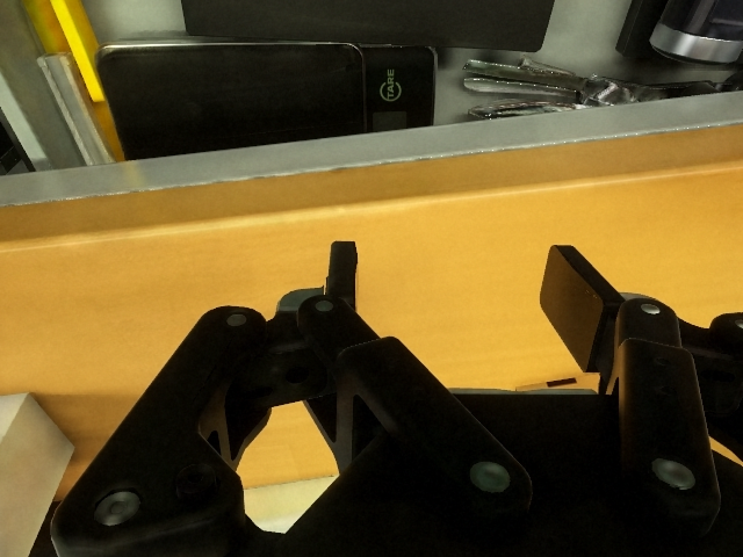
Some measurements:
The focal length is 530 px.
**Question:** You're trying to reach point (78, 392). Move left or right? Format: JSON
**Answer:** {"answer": "left"}

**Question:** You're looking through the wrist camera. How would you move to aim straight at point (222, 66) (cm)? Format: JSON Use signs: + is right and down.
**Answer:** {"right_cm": -10.4, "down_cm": -4.0}

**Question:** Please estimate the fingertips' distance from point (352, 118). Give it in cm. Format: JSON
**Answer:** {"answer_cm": 19.2}

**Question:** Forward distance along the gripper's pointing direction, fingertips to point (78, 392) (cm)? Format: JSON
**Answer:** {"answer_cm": 8.5}

